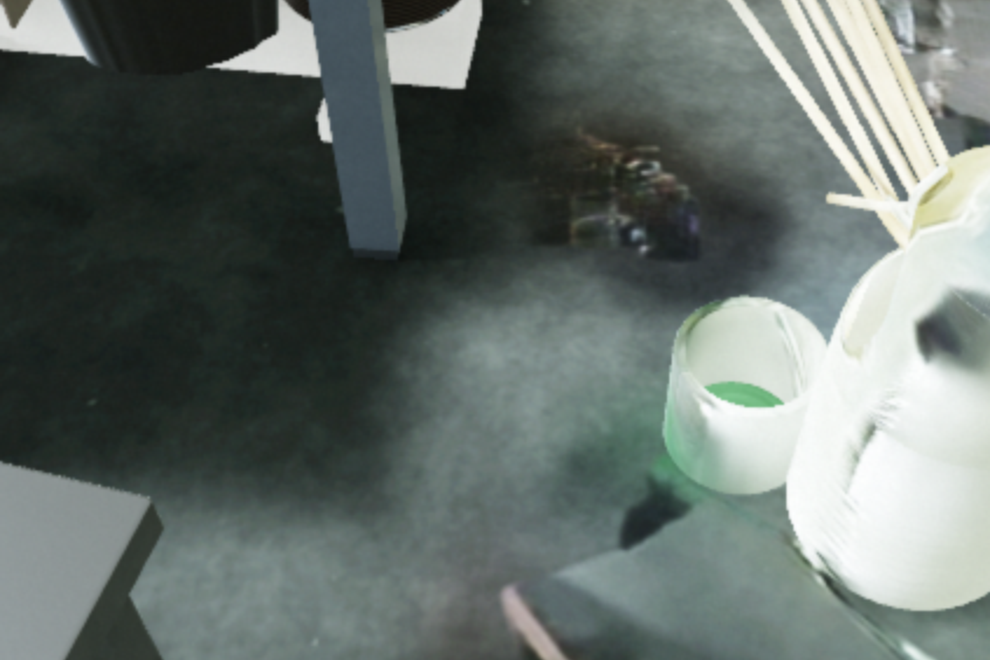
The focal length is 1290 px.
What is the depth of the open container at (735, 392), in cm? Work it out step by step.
Actual size ≈ 14.6 cm
Endpoints: (705, 486), (765, 300)
Size in the image = √((765 − 705)² + (486 − 300)²) = 195 px
Distance from the camera = focal length × actual size ÷ size in the image = 1290 × 14.6 ÷ 195 = 96.6 cm
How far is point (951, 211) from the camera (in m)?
0.691
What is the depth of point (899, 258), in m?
0.856
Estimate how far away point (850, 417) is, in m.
0.791
